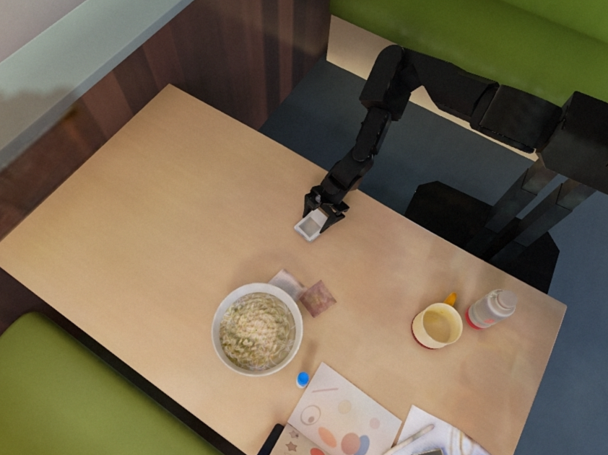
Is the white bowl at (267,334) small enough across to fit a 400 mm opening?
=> yep
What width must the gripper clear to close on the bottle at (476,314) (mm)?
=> approximately 64 mm
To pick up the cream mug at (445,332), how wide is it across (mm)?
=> approximately 119 mm
